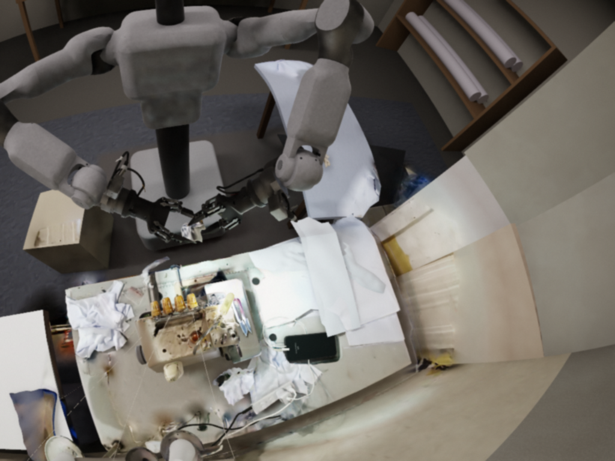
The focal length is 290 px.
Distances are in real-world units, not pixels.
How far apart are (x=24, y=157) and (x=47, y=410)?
67.4cm

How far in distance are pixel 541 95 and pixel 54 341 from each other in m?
2.180

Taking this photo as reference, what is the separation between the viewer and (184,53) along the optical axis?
1.966 feet

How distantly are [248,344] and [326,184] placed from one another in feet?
2.623

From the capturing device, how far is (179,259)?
1483 mm

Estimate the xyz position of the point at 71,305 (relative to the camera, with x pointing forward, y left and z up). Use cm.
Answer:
(64.4, 69.1, -21.9)

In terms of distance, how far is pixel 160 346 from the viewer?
55.8 centimetres

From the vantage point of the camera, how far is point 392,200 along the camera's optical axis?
212.6 cm

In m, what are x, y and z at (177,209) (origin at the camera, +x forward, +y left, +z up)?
(0.674, 0.320, 0.053)

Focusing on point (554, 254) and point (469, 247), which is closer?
point (554, 254)

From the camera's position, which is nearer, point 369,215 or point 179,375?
point 179,375

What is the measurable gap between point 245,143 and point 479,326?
1.717 metres

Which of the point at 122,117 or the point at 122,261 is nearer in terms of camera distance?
the point at 122,261

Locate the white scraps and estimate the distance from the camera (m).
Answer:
(263, 374), 0.740 m

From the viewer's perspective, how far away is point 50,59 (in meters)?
0.412

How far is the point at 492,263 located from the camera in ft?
2.486

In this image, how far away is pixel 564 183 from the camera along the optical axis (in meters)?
0.536

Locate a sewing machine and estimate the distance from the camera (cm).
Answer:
(163,330), 57.3 cm

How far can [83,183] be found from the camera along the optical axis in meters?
0.508

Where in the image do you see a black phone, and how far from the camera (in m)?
(302, 349), 0.834 m
